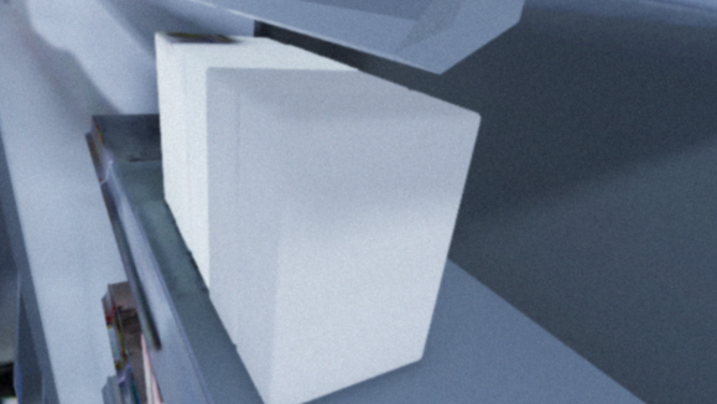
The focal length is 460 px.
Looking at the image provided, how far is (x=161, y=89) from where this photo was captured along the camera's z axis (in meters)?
0.489

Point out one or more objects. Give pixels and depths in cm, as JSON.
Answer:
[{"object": "white box", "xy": [370, 268], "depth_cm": 28.7}]

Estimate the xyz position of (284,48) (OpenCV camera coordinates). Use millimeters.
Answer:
(-73, -150, 458)

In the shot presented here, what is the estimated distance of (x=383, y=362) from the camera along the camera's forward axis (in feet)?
1.103

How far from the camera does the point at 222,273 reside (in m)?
0.349

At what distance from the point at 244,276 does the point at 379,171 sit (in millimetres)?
118

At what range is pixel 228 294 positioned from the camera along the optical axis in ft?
1.121

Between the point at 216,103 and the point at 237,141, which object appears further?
the point at 216,103

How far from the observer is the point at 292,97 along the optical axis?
26.3 cm

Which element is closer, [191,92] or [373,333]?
[373,333]

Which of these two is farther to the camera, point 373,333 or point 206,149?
point 206,149

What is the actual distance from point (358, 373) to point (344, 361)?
0.022m

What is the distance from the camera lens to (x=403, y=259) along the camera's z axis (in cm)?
30.0

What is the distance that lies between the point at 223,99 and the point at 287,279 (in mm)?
124

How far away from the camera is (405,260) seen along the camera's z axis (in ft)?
0.992

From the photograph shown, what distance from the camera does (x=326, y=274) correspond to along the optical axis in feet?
0.883

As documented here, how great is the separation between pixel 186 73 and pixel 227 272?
0.170 meters

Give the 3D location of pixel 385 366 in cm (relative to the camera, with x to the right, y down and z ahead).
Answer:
(2.0, 12.2, 34.0)
